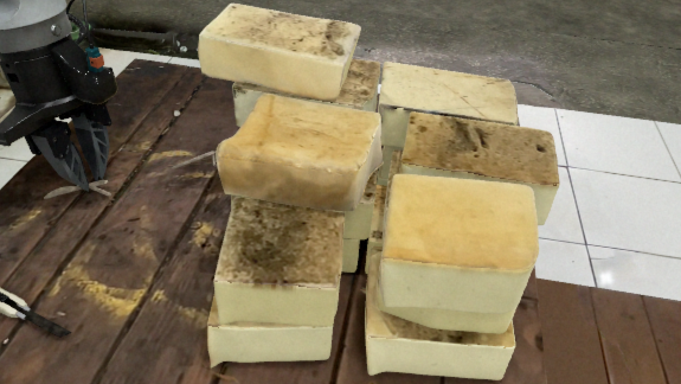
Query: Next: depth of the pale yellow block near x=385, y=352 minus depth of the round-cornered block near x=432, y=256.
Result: 7.3cm
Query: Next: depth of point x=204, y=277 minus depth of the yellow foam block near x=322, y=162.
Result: 8.6cm
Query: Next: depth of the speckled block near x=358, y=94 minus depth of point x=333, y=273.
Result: 12.7cm
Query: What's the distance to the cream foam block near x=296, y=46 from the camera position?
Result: 57.0cm
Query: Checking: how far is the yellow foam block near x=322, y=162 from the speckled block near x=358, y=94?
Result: 12.7cm
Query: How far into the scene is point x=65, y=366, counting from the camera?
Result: 50.5cm
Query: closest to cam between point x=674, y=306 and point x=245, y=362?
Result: point x=245, y=362
